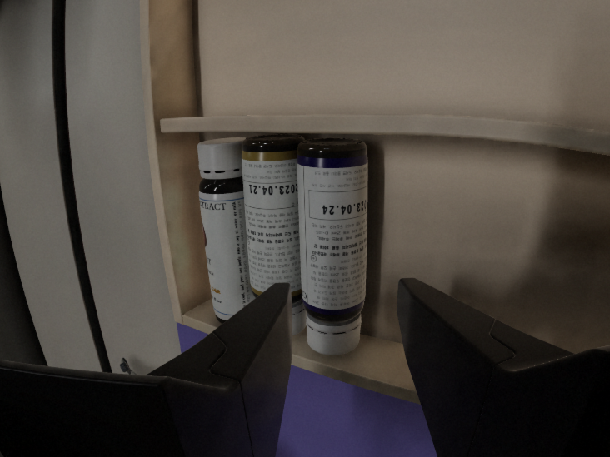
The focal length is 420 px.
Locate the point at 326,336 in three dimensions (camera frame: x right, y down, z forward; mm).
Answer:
(8, 39, 149)

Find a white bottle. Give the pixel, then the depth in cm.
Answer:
[339, 216], 13.3 cm

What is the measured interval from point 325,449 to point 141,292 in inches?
5.84

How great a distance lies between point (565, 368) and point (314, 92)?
129 millimetres

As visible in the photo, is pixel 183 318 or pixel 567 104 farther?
pixel 183 318

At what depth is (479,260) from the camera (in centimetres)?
13.5

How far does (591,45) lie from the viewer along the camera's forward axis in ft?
0.314

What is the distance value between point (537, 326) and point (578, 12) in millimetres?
105

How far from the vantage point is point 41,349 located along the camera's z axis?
1.431 feet

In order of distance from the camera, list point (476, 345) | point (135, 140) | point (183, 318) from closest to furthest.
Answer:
point (476, 345) < point (183, 318) < point (135, 140)

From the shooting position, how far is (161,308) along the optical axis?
0.246m

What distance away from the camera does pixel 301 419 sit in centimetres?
20.9

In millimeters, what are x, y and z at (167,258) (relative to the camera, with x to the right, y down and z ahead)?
(-61, 13, 178)

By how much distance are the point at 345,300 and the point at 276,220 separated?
0.037 m

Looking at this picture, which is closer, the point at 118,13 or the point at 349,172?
the point at 349,172

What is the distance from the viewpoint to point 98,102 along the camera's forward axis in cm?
22.0

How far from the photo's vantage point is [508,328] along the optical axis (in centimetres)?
6.9

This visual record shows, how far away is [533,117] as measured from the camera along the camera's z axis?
11.2 centimetres
